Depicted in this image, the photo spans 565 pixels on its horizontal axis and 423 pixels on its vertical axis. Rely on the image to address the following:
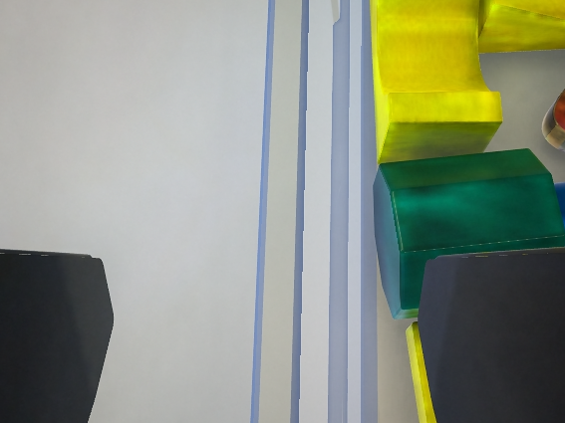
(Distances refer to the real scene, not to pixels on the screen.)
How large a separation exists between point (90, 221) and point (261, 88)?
0.219ft

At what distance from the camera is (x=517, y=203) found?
0.595 feet

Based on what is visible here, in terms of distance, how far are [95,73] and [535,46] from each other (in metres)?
0.14

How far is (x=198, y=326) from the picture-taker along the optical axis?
0.22m

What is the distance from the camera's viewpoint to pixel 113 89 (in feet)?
0.79

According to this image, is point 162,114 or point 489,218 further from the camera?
point 162,114

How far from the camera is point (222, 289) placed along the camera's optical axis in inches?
8.63

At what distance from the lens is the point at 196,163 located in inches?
9.11

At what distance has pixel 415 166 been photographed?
19.3 cm

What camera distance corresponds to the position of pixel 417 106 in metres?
0.20

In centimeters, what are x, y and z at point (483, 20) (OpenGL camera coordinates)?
(5.9, 5.6, -22.1)

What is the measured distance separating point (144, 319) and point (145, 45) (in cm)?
8.9

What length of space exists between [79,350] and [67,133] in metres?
0.16

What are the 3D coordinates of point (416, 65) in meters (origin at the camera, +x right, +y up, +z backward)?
(0.039, 0.042, -0.221)

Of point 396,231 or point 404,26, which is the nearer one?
point 396,231

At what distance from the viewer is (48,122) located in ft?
0.78

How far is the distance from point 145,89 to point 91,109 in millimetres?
18

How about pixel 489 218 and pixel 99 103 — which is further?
pixel 99 103

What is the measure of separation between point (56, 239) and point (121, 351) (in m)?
0.04

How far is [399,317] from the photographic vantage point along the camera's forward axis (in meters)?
0.20

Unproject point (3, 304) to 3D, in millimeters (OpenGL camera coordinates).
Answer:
(-24, -8, -66)

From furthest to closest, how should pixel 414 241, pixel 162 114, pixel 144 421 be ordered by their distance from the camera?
1. pixel 162 114
2. pixel 144 421
3. pixel 414 241

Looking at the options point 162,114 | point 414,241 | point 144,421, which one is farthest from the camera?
point 162,114
